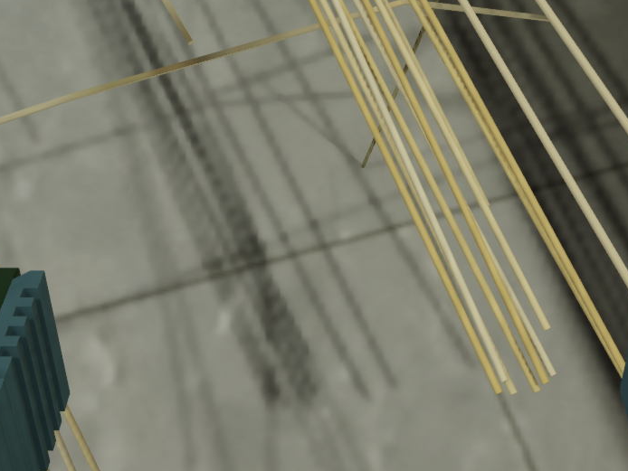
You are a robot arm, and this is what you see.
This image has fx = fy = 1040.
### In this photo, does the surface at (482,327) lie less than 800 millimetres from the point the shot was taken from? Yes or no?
yes

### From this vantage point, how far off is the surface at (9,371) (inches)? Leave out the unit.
5

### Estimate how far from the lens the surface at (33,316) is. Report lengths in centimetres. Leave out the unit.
14

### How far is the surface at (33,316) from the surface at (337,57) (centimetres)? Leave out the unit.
28

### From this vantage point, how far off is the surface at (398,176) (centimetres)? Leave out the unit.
39

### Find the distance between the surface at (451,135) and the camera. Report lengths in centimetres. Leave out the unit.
40

